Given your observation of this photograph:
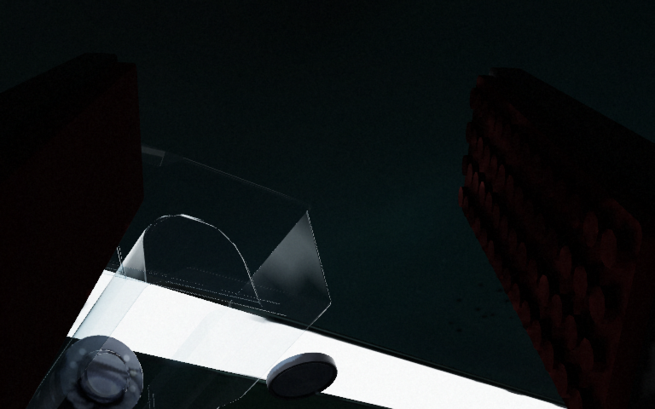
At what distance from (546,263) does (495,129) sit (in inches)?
0.90

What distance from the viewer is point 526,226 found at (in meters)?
0.078

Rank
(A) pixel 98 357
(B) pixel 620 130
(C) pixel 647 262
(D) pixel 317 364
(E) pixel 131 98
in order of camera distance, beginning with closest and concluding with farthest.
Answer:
1. (C) pixel 647 262
2. (B) pixel 620 130
3. (E) pixel 131 98
4. (A) pixel 98 357
5. (D) pixel 317 364

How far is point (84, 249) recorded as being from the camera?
0.264 feet

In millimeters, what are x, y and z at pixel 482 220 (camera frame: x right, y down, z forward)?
(21, 2, 98)

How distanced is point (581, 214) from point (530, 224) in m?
0.014

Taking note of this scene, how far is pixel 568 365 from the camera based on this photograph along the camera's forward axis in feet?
0.216

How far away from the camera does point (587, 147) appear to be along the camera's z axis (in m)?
0.070

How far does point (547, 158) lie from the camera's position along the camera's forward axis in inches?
2.92

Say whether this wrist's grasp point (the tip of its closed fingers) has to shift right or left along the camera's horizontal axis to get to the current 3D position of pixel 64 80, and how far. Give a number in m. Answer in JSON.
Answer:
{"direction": "left", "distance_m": 0.028}

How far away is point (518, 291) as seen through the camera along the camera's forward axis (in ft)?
0.263

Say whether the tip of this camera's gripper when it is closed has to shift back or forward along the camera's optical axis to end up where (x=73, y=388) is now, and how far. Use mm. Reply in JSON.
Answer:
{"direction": "forward", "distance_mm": 174}

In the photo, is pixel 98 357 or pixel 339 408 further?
pixel 339 408

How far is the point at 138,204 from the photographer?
107mm

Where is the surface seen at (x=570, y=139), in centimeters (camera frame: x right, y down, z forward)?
(2.5, -0.7, 7.4)

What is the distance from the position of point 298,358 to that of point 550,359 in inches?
11.38

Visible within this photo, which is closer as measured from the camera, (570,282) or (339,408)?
(570,282)

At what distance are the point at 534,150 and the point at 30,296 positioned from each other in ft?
0.172

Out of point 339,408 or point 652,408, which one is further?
point 339,408

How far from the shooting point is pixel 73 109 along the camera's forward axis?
7.8 cm

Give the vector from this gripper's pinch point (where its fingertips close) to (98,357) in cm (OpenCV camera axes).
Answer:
(-8.9, 7.2, 18.3)

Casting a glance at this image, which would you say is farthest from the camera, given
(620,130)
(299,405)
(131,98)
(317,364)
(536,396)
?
(536,396)

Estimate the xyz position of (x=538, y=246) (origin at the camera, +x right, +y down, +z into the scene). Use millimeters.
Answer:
(23, 5, 77)

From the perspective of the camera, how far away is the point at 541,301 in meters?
0.072

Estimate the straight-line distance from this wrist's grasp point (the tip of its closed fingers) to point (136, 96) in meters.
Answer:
0.025

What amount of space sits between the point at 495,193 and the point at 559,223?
0.86 inches
